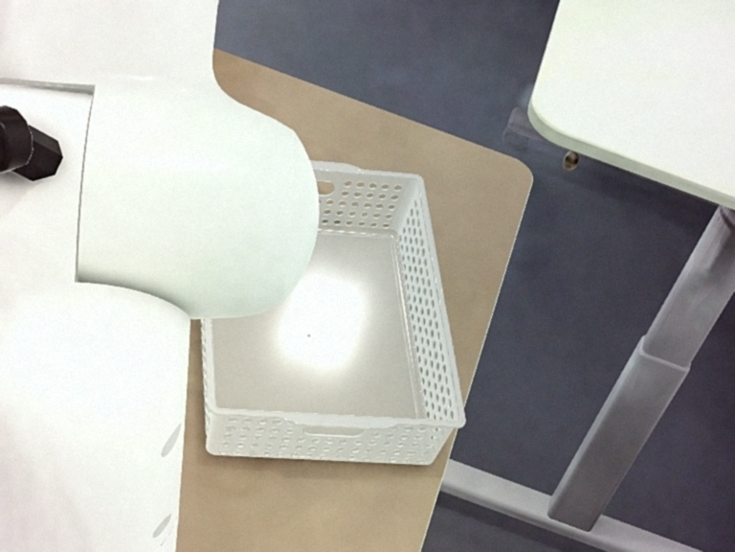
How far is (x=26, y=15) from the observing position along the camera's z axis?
0.759 m

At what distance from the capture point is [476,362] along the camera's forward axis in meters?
1.452

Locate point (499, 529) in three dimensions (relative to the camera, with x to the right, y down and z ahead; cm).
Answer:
(20.3, 39.1, 244.7)

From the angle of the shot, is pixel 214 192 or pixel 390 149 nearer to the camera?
pixel 214 192

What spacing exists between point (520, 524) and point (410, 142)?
1002mm

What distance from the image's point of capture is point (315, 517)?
1.300m

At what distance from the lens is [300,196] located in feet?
2.468

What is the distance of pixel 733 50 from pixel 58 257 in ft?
4.280

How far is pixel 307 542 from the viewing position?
1.283 metres

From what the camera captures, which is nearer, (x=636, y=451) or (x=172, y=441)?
(x=172, y=441)

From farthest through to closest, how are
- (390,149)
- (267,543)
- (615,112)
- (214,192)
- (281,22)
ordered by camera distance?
(281,22) → (615,112) → (390,149) → (267,543) → (214,192)

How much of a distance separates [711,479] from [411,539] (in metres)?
1.412

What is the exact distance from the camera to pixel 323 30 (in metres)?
3.147

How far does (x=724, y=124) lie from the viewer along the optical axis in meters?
1.777

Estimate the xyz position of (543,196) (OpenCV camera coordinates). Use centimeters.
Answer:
(32.9, -14.8, 297.1)

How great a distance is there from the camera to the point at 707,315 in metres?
2.028

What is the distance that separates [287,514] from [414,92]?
73.94 inches
